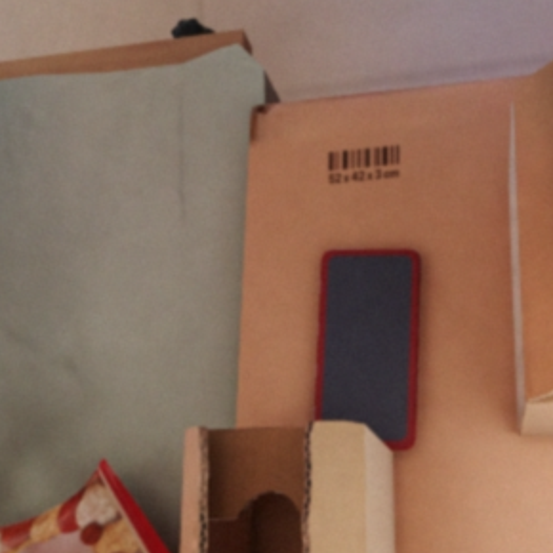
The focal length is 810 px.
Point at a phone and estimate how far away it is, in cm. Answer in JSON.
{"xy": [386, 330], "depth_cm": 63.2}
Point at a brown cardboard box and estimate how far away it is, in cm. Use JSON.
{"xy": [260, 508], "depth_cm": 61.4}
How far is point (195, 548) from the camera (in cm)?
43.7
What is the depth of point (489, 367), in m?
0.621
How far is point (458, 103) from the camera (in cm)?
68.1
